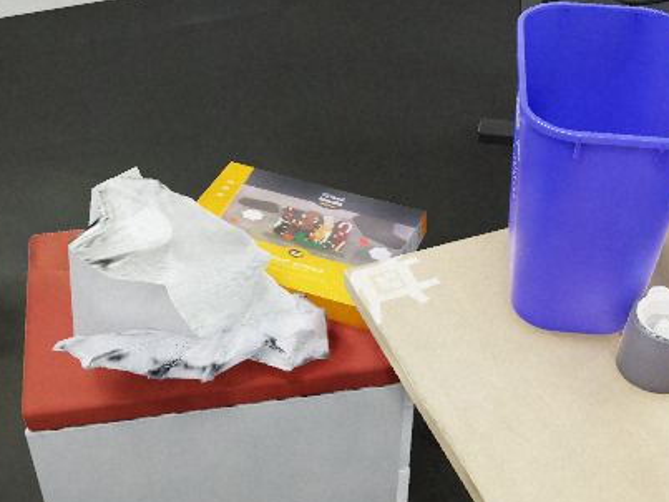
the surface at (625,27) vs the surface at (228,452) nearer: the surface at (625,27)
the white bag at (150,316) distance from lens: 4.6 ft
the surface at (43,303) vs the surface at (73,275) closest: the surface at (73,275)
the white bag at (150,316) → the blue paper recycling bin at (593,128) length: 2.1 ft
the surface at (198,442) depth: 5.1 ft
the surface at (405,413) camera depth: 5.3 ft
